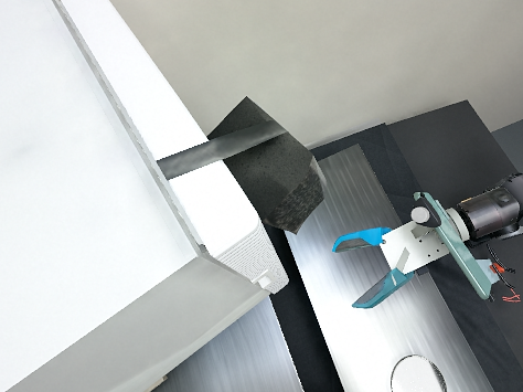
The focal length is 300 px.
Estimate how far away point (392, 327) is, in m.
0.61
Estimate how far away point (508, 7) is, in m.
0.75
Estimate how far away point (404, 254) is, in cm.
48.2
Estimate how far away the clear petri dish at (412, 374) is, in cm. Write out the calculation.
True size ≈ 10.2 cm
Edge pixels: (390, 388), (446, 388)
Size in the image = 446 − 390 = 56 px
Distance from the camera = focal length × true size / size in the image = 300 × 10.2 / 56 = 54.6 cm
